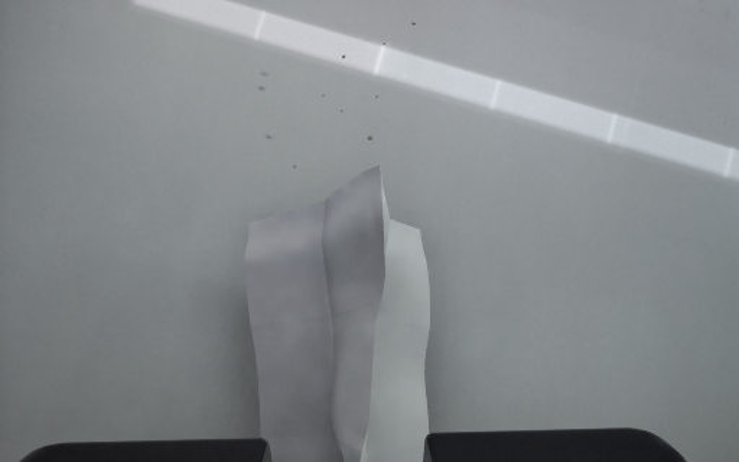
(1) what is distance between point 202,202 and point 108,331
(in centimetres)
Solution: 5.5 centimeters
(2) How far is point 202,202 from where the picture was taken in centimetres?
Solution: 23.0 centimeters
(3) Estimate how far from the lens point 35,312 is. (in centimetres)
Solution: 22.4 centimeters
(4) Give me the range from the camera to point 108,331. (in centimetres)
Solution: 22.4 centimeters
